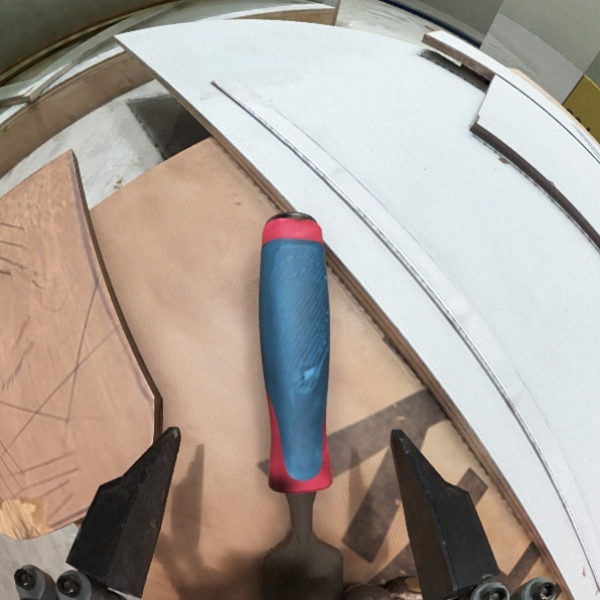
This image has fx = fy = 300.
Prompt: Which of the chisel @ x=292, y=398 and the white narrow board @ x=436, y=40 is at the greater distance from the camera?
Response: the white narrow board

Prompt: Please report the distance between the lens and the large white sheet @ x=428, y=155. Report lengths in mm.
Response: about 218 mm

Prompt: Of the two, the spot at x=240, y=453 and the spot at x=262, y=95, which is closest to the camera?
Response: the spot at x=240, y=453

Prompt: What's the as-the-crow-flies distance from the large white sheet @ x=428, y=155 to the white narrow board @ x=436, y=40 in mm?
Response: about 319 mm

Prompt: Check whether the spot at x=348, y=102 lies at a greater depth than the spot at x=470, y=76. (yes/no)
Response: no

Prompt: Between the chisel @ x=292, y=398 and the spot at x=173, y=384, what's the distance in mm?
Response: about 65 mm

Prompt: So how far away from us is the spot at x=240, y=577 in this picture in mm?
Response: about 104 mm

